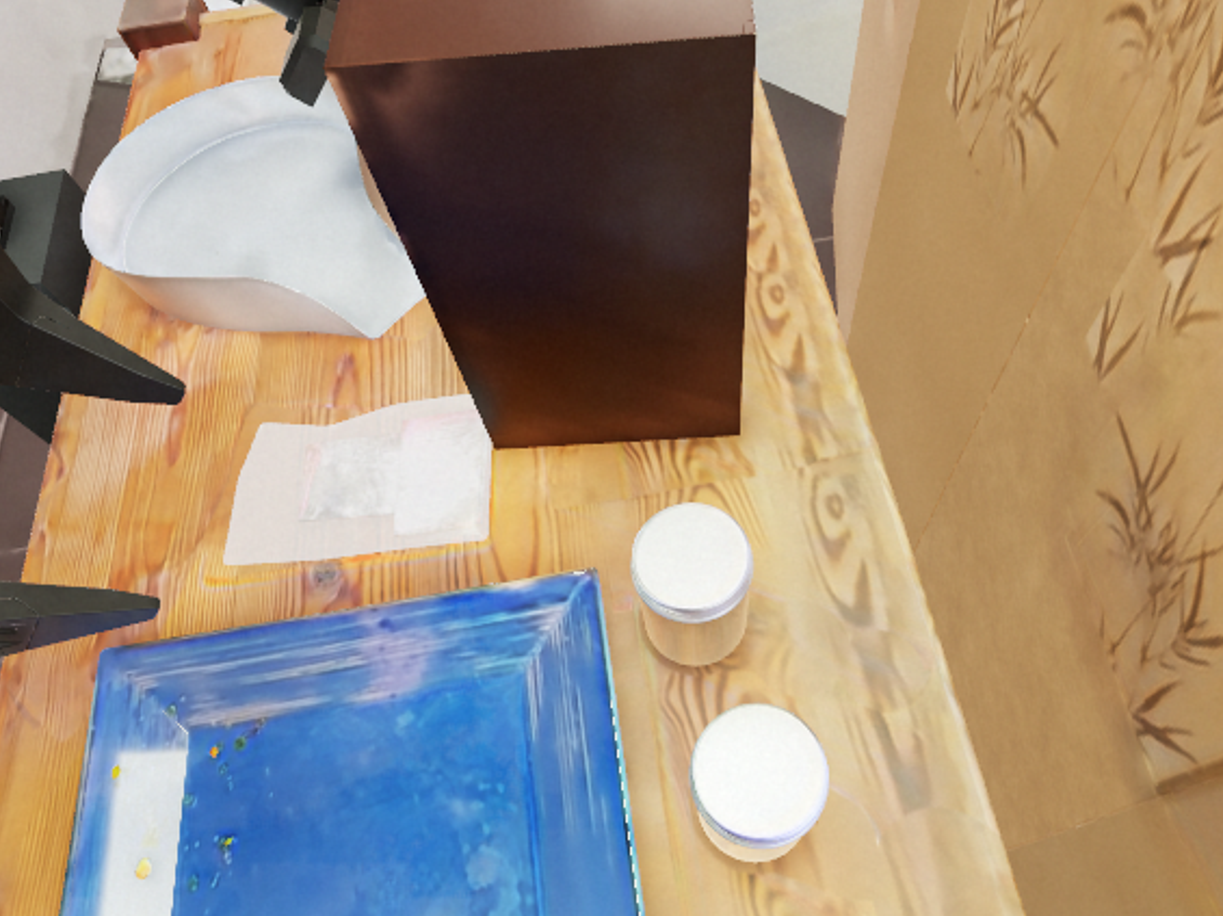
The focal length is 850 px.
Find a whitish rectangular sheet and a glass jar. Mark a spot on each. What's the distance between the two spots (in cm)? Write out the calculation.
Whitish rectangular sheet: pixel (358, 507), depth: about 58.5 cm
Glass jar: pixel (687, 646), depth: about 48.9 cm
Gap in the image plane: about 23.6 cm
Depth gap = 58.5 - 48.9 = 9.6 cm
Straight-line distance = sqrt(gap in the image plane^2 + depth gap^2) = sqrt(23.6^2 + 9.6^2) = 25.5 cm
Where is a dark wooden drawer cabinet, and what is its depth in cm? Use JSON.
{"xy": [522, 191], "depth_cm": 40.3}
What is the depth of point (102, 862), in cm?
47.2
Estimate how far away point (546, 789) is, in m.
0.484
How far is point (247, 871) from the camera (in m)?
0.477
